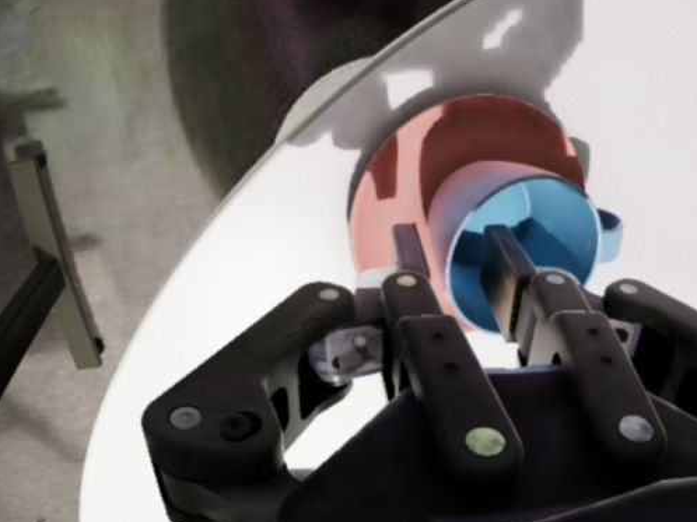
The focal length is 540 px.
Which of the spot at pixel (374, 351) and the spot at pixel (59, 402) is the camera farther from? spot at pixel (59, 402)
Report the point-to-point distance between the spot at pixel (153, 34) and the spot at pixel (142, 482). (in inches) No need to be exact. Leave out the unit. 43
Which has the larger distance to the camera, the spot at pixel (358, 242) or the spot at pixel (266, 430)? spot at pixel (358, 242)
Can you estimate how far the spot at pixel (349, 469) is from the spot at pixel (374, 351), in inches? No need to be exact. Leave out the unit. 2
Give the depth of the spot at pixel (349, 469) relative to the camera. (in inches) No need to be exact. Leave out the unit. 3
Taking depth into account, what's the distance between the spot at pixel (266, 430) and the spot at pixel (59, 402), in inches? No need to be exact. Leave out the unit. 65
